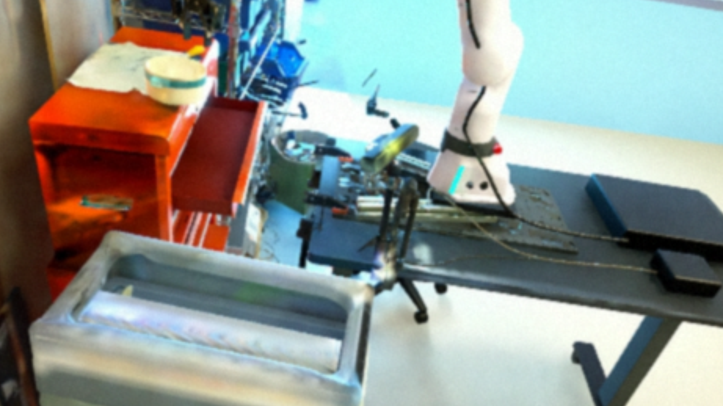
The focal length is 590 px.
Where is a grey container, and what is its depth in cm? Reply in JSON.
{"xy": [108, 361], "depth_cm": 87.5}
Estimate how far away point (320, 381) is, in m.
0.86
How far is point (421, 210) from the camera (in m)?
1.41
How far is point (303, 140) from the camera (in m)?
2.88
